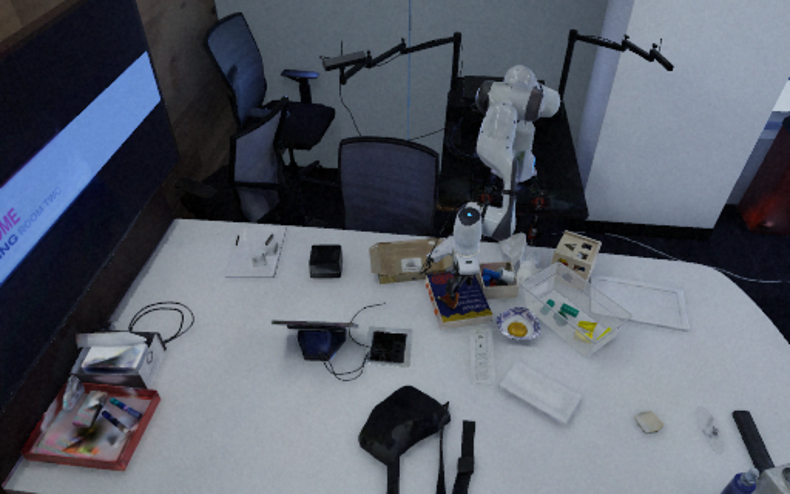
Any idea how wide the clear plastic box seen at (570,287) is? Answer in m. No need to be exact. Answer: 0.2 metres.
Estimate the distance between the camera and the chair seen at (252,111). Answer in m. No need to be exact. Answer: 3.1 metres.
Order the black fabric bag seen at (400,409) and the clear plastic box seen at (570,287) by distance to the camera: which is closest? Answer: The black fabric bag.
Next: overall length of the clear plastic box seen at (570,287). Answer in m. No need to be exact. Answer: 0.3 metres.
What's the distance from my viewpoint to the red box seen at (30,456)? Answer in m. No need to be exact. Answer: 1.6 metres.
